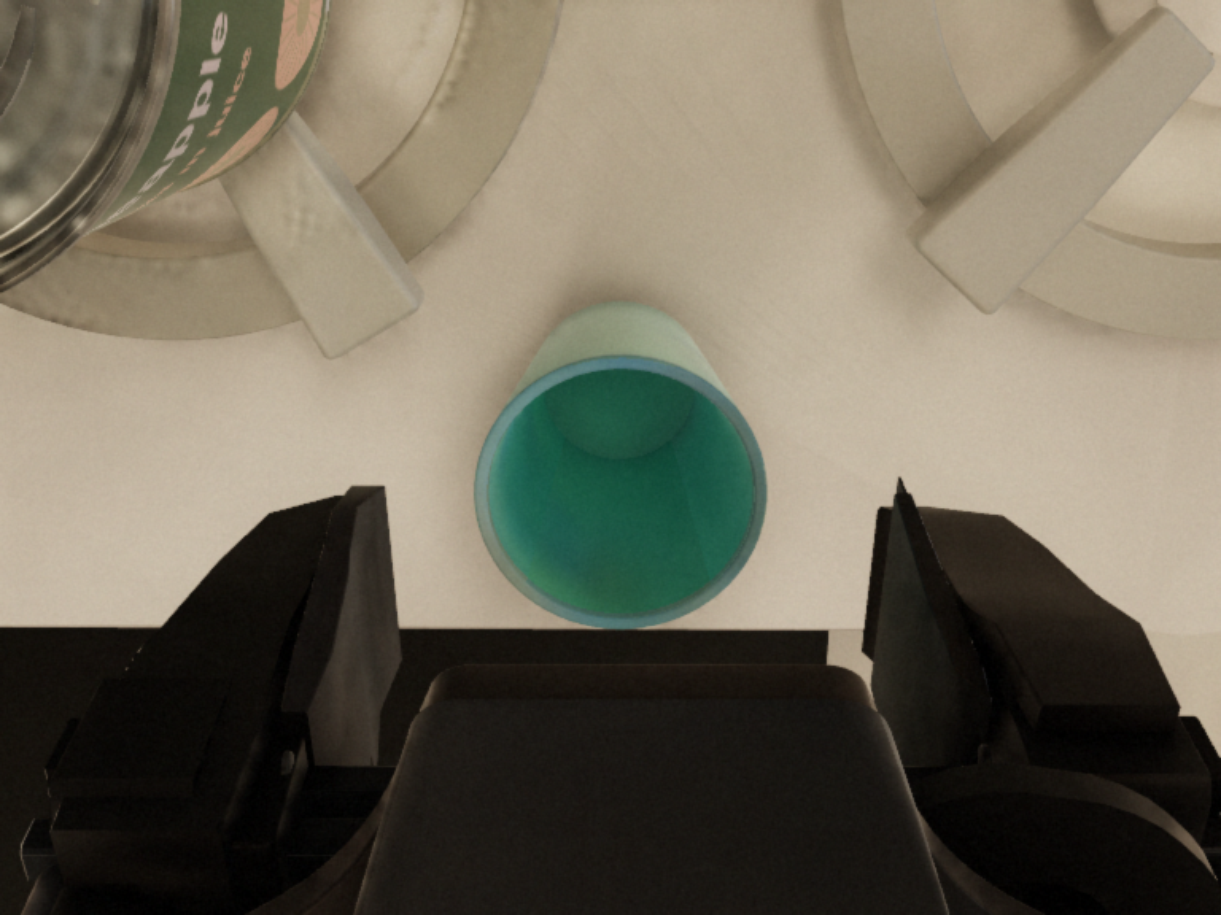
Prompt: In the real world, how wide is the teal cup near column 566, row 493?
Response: Width-wise, the teal cup near column 566, row 493 comes in at 40 millimeters.

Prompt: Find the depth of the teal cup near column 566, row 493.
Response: The photo places the teal cup near column 566, row 493 at a depth of 224 millimeters.

